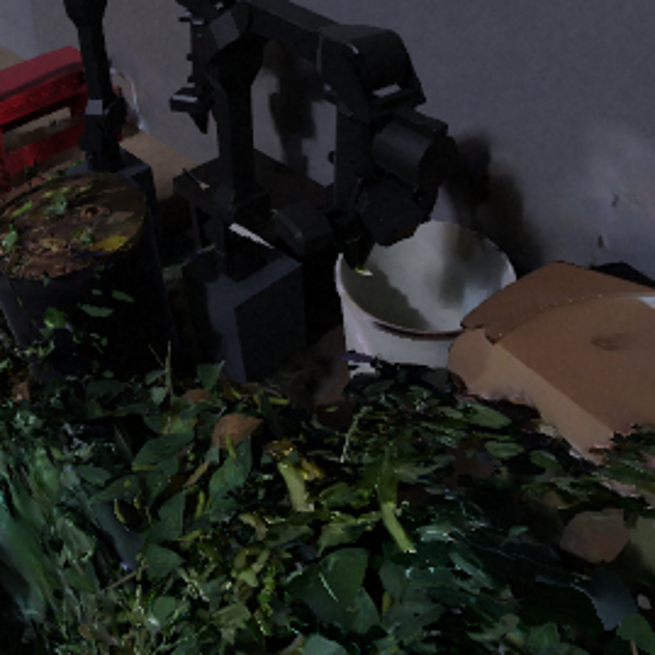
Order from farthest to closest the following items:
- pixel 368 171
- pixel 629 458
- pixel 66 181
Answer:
pixel 66 181 → pixel 368 171 → pixel 629 458

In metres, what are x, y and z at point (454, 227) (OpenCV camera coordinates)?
(0.191, -0.153, 0.950)

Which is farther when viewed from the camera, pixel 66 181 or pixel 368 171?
pixel 66 181

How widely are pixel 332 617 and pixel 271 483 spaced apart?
16.5cm

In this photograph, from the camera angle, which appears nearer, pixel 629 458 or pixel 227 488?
pixel 629 458

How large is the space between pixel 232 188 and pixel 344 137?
29.6 cm

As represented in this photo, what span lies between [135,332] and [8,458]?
0.273 meters

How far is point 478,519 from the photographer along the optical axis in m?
0.497

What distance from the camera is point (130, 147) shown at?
1.703 metres

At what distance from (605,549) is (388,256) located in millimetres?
615

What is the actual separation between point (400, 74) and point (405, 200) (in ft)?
0.427

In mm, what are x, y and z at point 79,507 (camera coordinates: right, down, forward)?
(-311, 216, 726)

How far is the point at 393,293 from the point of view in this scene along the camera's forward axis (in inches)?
41.01

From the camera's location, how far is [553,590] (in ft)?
1.445

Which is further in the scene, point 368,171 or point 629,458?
point 368,171

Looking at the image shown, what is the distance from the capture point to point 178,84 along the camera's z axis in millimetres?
1502

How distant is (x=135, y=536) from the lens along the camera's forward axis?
739 millimetres

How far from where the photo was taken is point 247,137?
82.7cm

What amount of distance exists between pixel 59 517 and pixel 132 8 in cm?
132.7

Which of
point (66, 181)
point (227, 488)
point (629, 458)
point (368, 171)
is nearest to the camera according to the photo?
point (629, 458)

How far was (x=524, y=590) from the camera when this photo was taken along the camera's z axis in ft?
1.508

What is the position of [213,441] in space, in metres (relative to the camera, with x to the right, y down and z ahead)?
(-0.137, 0.133, 0.737)

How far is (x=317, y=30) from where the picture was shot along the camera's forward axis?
58.2cm
